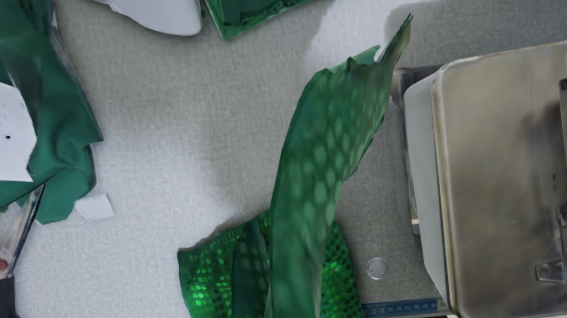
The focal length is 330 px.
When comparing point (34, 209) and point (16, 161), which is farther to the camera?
point (34, 209)

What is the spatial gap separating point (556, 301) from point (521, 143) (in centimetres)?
13.4

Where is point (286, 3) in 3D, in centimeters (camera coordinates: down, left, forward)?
(-16.6, -0.4, 35.5)

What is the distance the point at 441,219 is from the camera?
274mm

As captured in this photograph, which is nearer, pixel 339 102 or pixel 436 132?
pixel 339 102

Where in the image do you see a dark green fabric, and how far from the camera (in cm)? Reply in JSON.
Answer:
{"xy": [62, 191], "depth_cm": 39.2}

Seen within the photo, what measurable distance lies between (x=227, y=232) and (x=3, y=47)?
300mm

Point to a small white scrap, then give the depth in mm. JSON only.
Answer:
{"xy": [102, 210], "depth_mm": 391}

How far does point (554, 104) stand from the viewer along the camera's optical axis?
25.0 centimetres

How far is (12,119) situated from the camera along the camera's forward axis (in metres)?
0.338

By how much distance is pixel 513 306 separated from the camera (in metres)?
0.265

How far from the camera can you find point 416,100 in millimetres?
296

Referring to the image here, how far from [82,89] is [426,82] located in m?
0.360

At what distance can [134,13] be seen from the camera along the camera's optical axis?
1.171ft

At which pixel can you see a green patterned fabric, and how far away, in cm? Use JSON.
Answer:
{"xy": [344, 110], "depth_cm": 10.6}

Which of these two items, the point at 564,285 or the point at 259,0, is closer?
the point at 564,285

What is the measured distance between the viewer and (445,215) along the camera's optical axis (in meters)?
0.267

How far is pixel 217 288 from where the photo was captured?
0.379 meters

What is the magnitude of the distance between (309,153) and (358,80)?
3.2 cm

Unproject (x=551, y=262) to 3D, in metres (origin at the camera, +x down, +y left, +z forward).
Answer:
(0.084, -0.217, 0.259)
